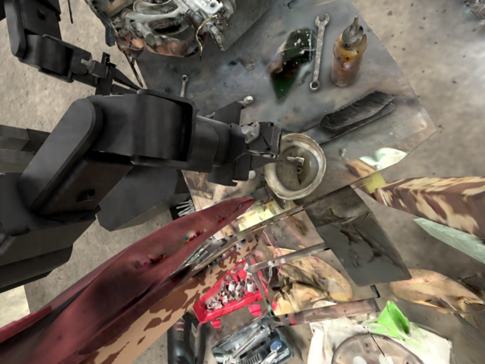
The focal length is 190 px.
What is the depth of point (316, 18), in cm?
41.4
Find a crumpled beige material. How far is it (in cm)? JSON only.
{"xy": [291, 283], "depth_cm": 87.1}
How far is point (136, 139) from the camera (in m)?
0.18
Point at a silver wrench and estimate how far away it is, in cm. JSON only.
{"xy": [319, 44], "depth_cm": 40.5}
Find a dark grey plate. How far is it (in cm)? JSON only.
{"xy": [375, 252], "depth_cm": 34.7}
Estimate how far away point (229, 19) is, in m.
0.40
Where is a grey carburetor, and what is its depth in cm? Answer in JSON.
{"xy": [110, 40], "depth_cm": 40.8}
